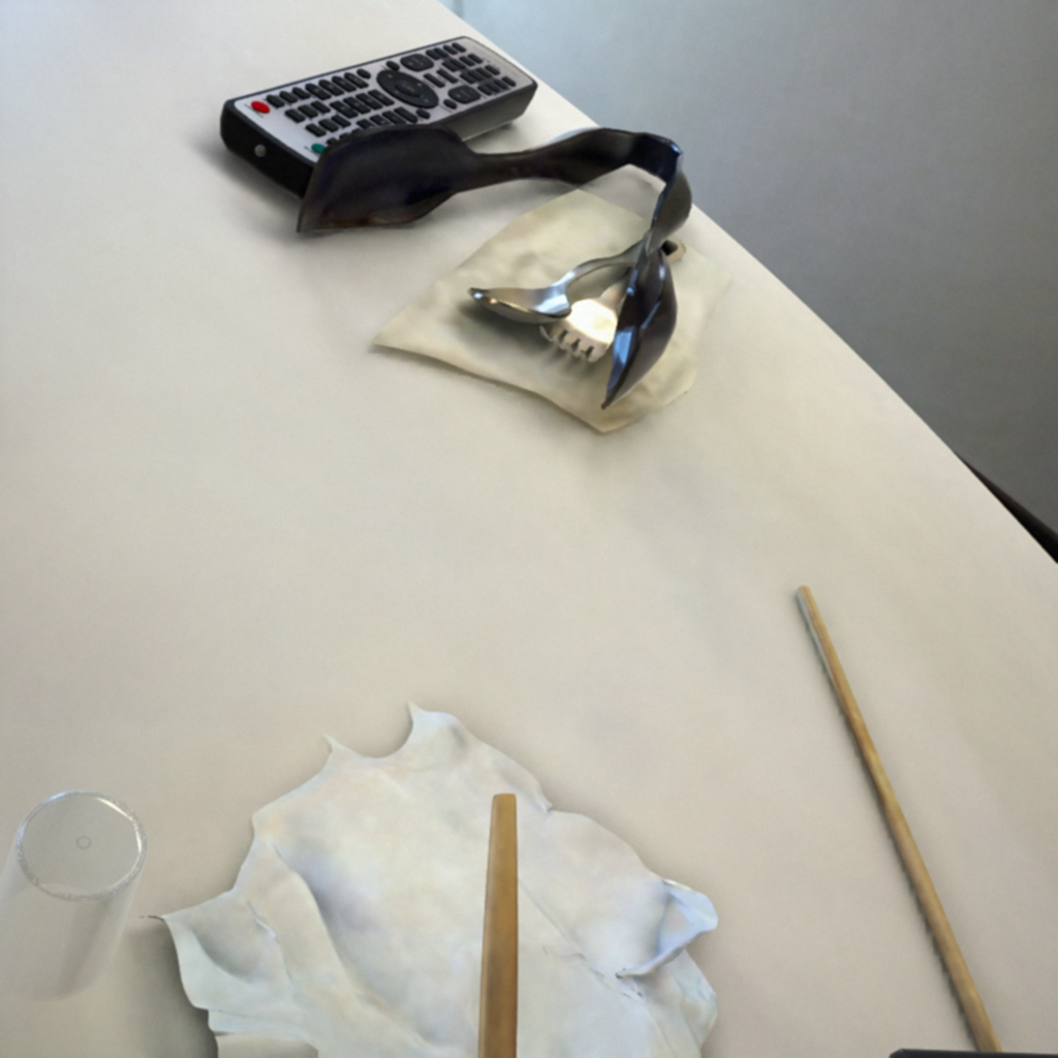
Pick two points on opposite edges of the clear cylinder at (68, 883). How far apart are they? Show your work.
Actual size ≈ 4.2 cm
Endpoints: (29, 1000), (99, 791)
Apparent size = √((99 - 29)² + (1000 - 791)²) = 220 px
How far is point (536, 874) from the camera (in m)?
0.276
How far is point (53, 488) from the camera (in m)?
0.303
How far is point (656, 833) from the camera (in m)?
0.307
